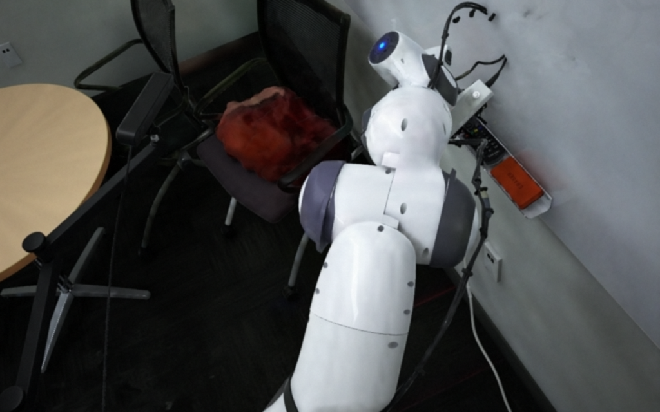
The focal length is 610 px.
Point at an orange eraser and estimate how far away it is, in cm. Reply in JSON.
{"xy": [519, 181], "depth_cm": 123.3}
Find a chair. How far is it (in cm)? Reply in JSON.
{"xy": [310, 71], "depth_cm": 199.2}
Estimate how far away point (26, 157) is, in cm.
194.3
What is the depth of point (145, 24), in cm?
226.3
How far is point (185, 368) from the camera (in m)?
2.189
